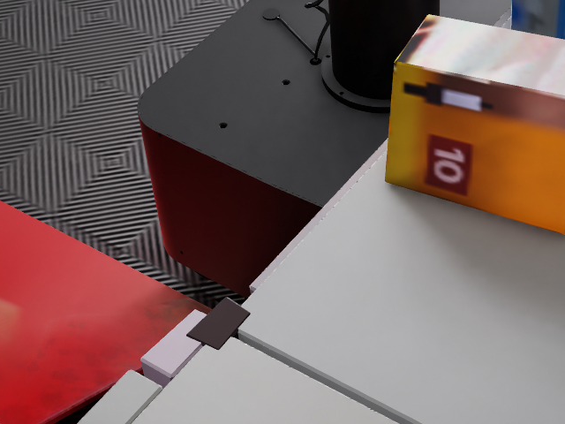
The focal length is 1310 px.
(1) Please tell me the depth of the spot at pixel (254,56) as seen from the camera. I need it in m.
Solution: Approx. 2.00 meters
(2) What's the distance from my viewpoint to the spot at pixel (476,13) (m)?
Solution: Approx. 2.04 meters
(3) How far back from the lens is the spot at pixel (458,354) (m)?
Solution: Approx. 0.70 meters
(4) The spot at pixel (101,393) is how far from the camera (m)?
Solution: Approx. 1.90 meters
